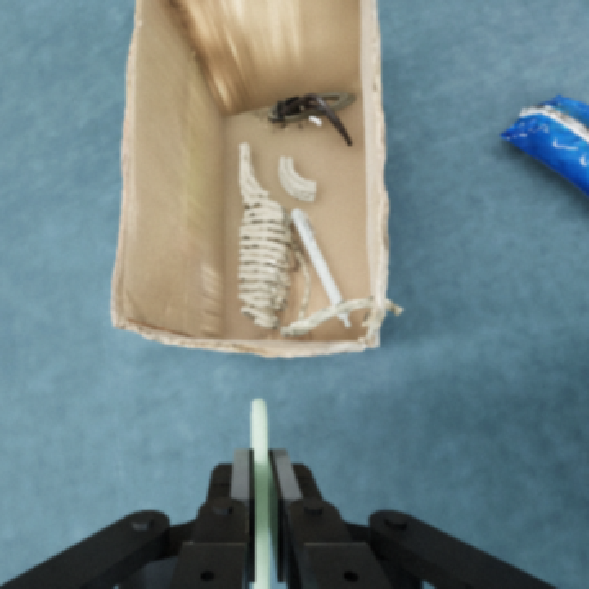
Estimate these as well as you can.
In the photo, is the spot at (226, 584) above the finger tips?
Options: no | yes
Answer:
no
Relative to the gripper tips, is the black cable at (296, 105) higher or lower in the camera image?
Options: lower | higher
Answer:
higher
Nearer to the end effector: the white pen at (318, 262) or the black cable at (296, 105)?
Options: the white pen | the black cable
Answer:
the white pen
